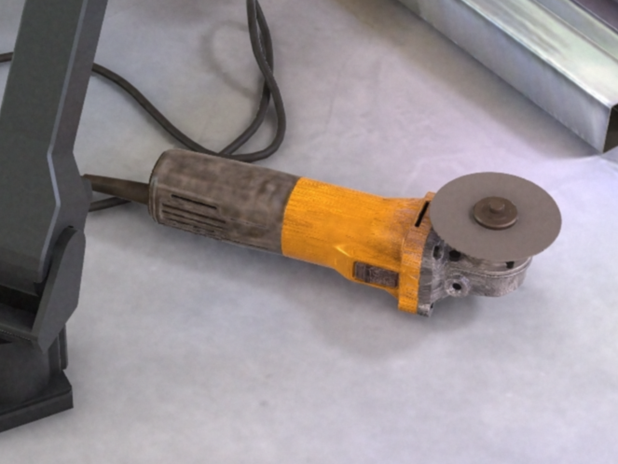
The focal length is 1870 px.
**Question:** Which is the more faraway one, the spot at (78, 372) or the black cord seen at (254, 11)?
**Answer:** black cord seen at (254, 11)

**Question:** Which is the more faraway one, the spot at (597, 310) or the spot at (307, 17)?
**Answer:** spot at (307, 17)

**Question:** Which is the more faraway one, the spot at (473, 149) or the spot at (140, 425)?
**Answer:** spot at (473, 149)

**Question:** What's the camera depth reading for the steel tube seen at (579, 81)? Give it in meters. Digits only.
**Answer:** 1.39

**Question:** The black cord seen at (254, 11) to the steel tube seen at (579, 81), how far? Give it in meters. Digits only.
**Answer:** 0.26

